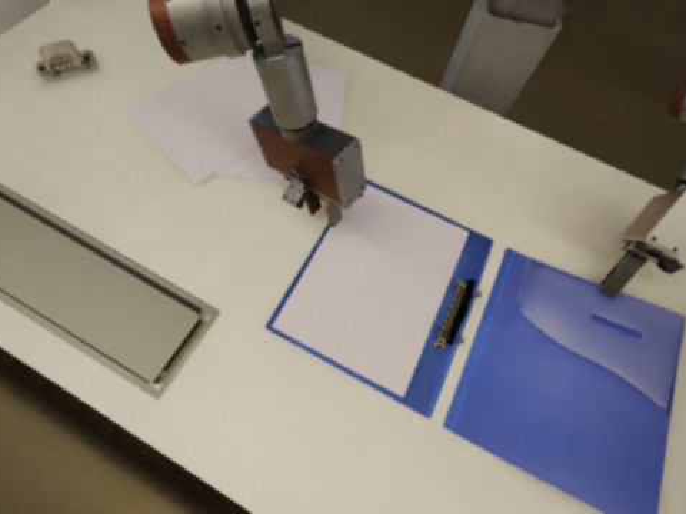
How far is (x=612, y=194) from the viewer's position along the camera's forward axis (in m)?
0.73

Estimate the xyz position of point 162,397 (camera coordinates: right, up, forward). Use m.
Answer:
(-0.241, -0.187, 0.507)

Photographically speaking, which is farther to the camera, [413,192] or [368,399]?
[413,192]

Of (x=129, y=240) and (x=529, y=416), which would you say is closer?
(x=529, y=416)

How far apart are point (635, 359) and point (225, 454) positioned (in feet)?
1.94

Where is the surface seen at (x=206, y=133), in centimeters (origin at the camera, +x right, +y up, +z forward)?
(-24.7, 22.3, 68.8)

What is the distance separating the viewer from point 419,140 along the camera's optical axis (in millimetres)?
738

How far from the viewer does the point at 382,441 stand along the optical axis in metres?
0.52

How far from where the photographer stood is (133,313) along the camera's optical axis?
546 mm

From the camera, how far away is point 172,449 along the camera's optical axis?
48.4cm

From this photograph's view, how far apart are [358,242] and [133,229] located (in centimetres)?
35.7

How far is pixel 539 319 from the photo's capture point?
0.60m

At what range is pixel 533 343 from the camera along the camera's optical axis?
0.59 m

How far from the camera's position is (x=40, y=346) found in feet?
1.69

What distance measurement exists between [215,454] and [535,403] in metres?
0.44

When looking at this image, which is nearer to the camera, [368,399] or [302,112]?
[302,112]

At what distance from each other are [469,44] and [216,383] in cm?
76.6
